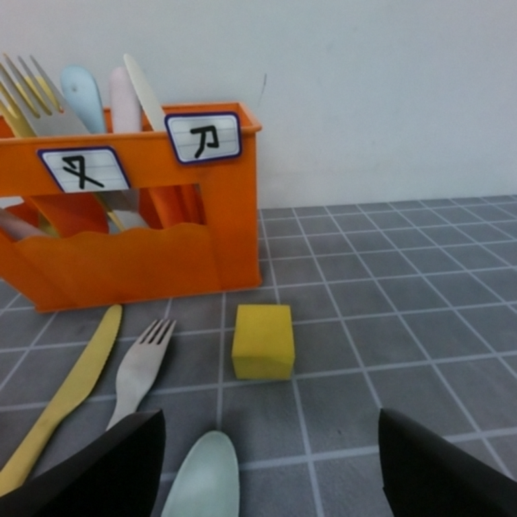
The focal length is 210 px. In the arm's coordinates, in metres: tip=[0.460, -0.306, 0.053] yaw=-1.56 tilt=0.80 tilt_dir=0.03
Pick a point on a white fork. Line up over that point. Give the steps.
White fork: at (146, 358)
Spot straight below the gripper: (268, 461)
Offset right in the picture ≈ -0.076 m
Offset up in the picture ≈ 0.047 m
Picture right, in the arm's axes = (cos(yaw), sin(yaw)) = (cos(-1.56), sin(-1.56)) = (0.011, -1.000)
Picture up, in the arm's axes = (-sin(yaw), cos(yaw)) = (1.000, 0.011)
Move = offset right * picture right + offset up * picture up = -0.076 * (0.011, -1.000) + 0.047 * (1.000, 0.011) = (0.046, 0.077) m
Goal = tip + move = (0.460, -0.306) + (0.046, 0.077) = (0.506, -0.229) m
Length of the move = sqrt(0.046^2 + 0.077^2) = 0.090 m
Lined up to begin with (within 0.02 m)? 0.090 >= 0.02, so no
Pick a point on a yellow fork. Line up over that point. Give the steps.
Yellow fork: at (23, 127)
Spot straight below the gripper: (268, 461)
Offset right in the picture ≈ -0.132 m
Offset up in the picture ≈ 0.122 m
Picture right, in the arm's axes = (cos(yaw), sin(yaw)) = (cos(-1.56), sin(-1.56)) = (0.011, -1.000)
Picture up, in the arm's axes = (-sin(yaw), cos(yaw)) = (1.000, 0.011)
Move = offset right * picture right + offset up * picture up = -0.132 * (0.011, -1.000) + 0.122 * (1.000, 0.011) = (0.121, 0.133) m
Goal = tip + move = (0.460, -0.306) + (0.121, 0.133) = (0.581, -0.173) m
Length of the move = sqrt(0.121^2 + 0.133^2) = 0.180 m
Lined up to begin with (within 0.02 m)? 0.180 >= 0.02, so no
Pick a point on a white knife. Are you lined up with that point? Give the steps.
White knife: at (143, 91)
Spot straight below the gripper: (268, 461)
Offset right in the picture ≈ -0.076 m
Offset up in the picture ≈ 0.160 m
Picture right, in the arm's axes = (cos(yaw), sin(yaw)) = (cos(-1.56), sin(-1.56)) = (0.011, -1.000)
Picture up, in the arm's axes = (-sin(yaw), cos(yaw)) = (1.000, 0.011)
Move = offset right * picture right + offset up * picture up = -0.076 * (0.011, -1.000) + 0.160 * (1.000, 0.011) = (0.159, 0.078) m
Goal = tip + move = (0.460, -0.306) + (0.159, 0.078) = (0.619, -0.228) m
Length of the move = sqrt(0.159^2 + 0.078^2) = 0.177 m
Lined up (within 0.02 m)? 0.177 >= 0.02, so no
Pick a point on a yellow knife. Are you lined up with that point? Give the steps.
Yellow knife: at (81, 372)
Spot straight below the gripper: (268, 461)
Offset right in the picture ≈ -0.122 m
Offset up in the picture ≈ 0.042 m
Picture right, in the arm's axes = (cos(yaw), sin(yaw)) = (cos(-1.56), sin(-1.56)) = (0.011, -1.000)
Picture up, in the arm's axes = (-sin(yaw), cos(yaw)) = (1.000, 0.011)
Move = offset right * picture right + offset up * picture up = -0.122 * (0.011, -1.000) + 0.042 * (1.000, 0.011) = (0.041, 0.122) m
Goal = tip + move = (0.460, -0.306) + (0.041, 0.122) = (0.501, -0.184) m
Length of the move = sqrt(0.041^2 + 0.122^2) = 0.129 m
Lined up (within 0.02 m)? 0.129 >= 0.02, so no
